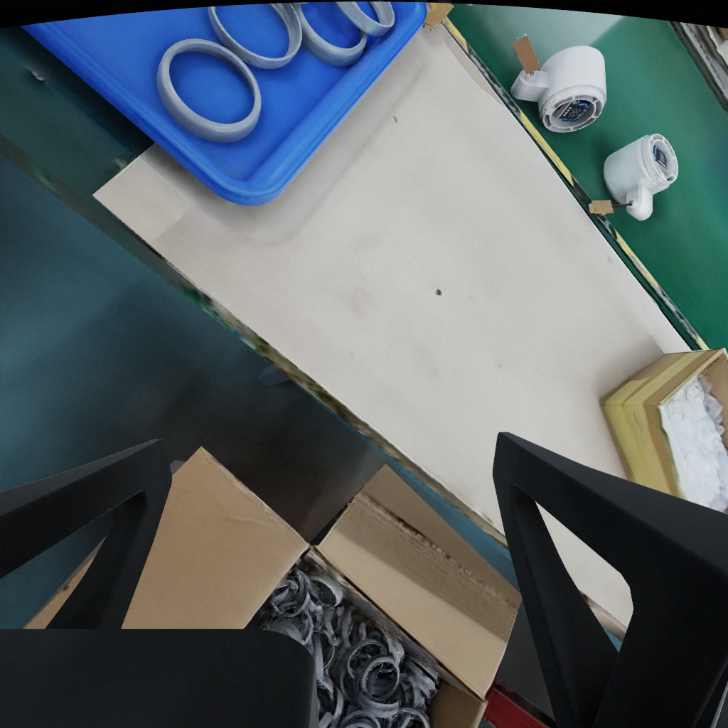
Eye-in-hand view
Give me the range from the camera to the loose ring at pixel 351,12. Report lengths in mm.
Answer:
323 millimeters
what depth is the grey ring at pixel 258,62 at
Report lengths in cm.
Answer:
29.8 centimeters
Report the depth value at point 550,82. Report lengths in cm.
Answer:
42.9 centimeters
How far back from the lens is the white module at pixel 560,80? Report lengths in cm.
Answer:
42.2 centimeters
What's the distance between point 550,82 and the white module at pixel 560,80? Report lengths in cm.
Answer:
1.0 centimeters
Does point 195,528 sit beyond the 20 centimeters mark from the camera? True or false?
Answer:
true
